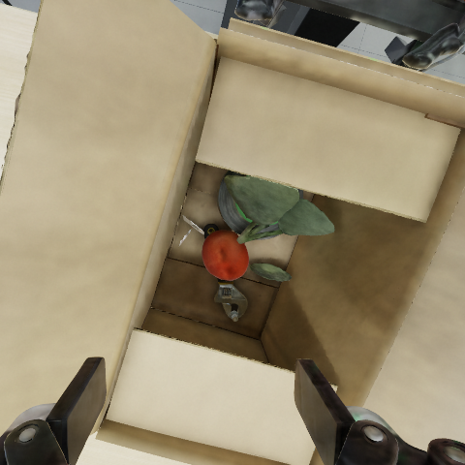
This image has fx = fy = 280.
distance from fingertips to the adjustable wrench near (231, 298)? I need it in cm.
About 34.5 centimeters straight-line.
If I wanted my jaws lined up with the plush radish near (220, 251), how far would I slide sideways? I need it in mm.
About 30 millimeters to the right.
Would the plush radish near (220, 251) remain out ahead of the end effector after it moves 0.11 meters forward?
yep
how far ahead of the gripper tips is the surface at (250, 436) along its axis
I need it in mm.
Roughly 104 millimeters.
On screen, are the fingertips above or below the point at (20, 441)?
In the photo, the fingertips are above the point at (20, 441).
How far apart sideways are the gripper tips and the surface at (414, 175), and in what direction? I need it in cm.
Maybe 17.1 centimeters to the right.
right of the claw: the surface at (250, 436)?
yep
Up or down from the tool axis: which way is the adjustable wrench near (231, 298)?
It's down.
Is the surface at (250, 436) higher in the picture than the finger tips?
Nope.
